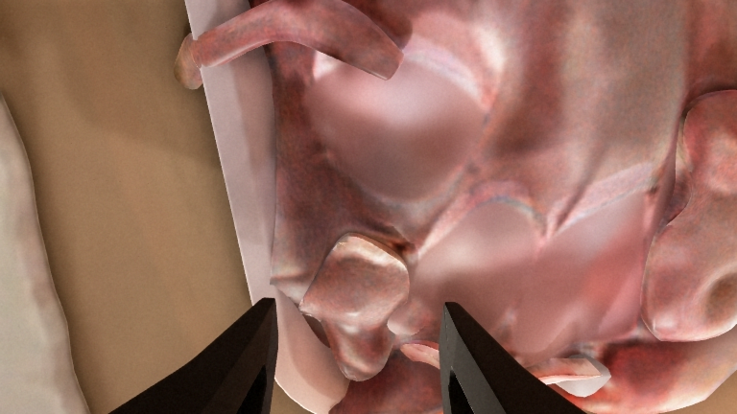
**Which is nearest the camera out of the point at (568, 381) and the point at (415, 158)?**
the point at (415, 158)

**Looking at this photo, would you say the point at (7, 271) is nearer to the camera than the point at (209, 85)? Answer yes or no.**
no

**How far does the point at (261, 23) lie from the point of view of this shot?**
Around 4.5 in.

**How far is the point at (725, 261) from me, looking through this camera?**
Approximately 5.0 in.

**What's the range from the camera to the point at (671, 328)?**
Depth: 5.3 in.

